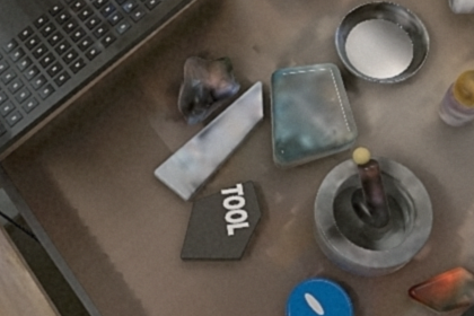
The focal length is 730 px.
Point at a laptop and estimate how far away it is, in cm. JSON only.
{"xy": [34, 26], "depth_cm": 83.7}
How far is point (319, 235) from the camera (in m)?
0.701
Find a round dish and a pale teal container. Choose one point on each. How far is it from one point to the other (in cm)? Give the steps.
Round dish: at (395, 55), depth ≈ 79.8 cm
Pale teal container: at (315, 112), depth ≈ 74.1 cm
Gap across the image ≈ 11.5 cm
Depth gap = 79.8 - 74.1 = 5.7 cm
Total distance = sqrt(gap across the image^2 + depth gap^2) = sqrt(11.5^2 + 5.7^2) = 12.8 cm
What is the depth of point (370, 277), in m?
0.713
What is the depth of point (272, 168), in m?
0.763
